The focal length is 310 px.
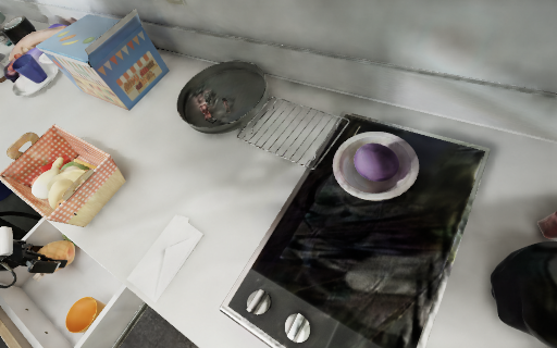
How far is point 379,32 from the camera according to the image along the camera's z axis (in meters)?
0.599

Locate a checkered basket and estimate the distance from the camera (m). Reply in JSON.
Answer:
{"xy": [90, 203], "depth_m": 0.706}

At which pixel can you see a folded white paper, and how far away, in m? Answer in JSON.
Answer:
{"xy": [176, 244], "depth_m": 0.633}

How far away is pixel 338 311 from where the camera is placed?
49.8 centimetres

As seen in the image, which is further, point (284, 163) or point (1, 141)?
point (1, 141)

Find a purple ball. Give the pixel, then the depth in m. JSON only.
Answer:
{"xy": [368, 159], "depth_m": 0.569}

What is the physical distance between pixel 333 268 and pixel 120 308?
50.5 centimetres

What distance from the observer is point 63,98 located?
106.1cm

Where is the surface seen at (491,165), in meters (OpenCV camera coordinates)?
(0.402, -0.015, 0.578)

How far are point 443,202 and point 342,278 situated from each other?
0.231m

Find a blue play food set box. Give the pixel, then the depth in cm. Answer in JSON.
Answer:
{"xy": [104, 51], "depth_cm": 81.2}

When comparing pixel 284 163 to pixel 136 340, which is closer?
pixel 284 163

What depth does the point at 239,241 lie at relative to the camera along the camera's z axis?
0.612m

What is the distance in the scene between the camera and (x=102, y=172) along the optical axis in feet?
2.279

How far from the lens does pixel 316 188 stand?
2.071 ft

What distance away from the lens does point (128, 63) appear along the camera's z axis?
2.888 ft

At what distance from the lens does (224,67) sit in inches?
35.75

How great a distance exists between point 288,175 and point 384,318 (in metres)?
0.327

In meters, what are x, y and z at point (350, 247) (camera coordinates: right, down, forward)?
(0.130, 0.132, 0.550)

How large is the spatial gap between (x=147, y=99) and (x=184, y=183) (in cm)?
37.9

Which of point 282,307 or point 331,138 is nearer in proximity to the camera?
point 282,307

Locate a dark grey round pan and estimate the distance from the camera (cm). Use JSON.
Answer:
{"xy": [242, 85], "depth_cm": 86.7}
